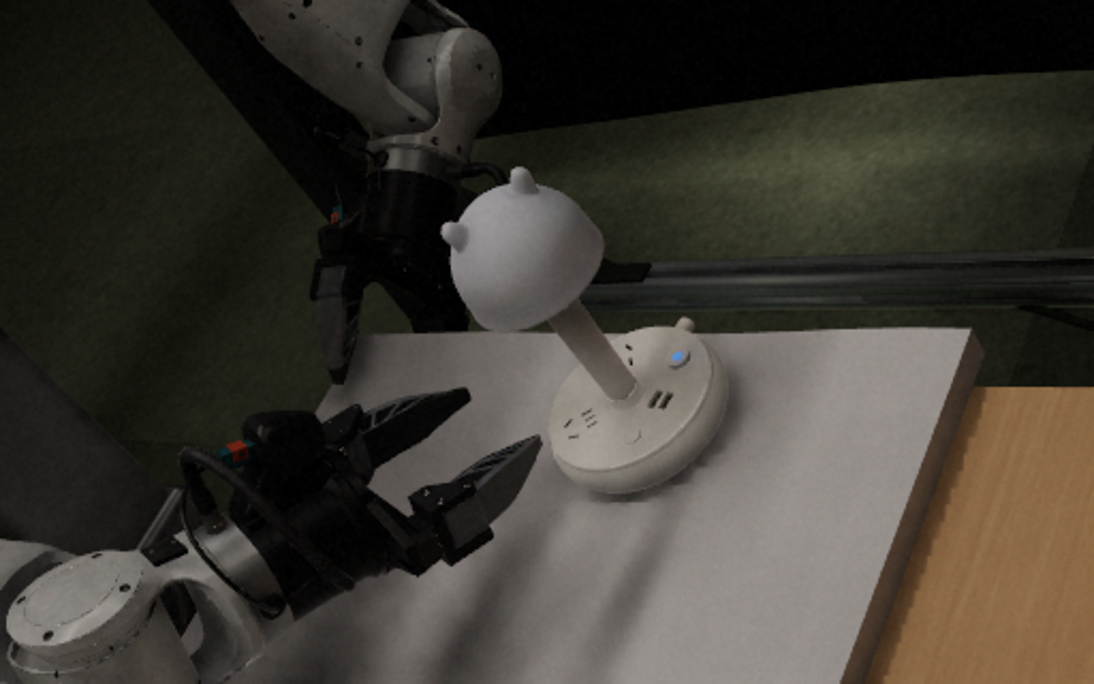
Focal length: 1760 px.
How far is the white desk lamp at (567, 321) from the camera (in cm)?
106.9
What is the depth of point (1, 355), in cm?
115.7
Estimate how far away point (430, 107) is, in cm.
135.2
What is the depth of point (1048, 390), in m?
0.994
